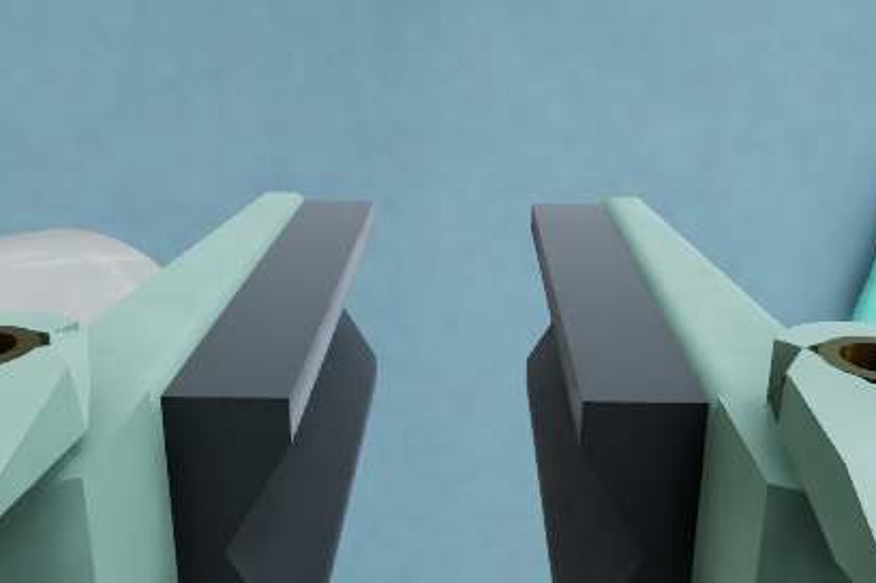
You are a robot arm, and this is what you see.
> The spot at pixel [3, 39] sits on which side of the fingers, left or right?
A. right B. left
B
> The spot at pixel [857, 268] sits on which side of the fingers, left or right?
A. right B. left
A
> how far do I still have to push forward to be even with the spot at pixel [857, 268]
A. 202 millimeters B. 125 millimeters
B
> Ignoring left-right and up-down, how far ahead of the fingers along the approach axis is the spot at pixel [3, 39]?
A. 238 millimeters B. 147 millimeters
B
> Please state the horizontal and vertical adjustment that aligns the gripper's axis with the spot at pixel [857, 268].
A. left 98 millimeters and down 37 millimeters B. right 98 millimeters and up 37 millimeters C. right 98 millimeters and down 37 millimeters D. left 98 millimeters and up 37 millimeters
C
